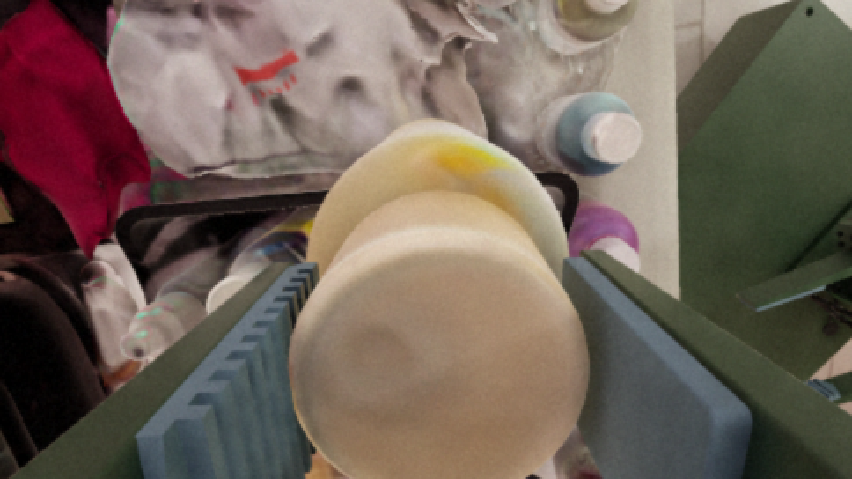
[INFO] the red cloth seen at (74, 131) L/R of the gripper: Left.
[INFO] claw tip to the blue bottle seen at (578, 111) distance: 11.8 inches.
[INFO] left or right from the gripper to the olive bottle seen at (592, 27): Right.
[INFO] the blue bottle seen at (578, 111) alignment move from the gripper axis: Right by 3.9 inches, then up by 1.4 inches.
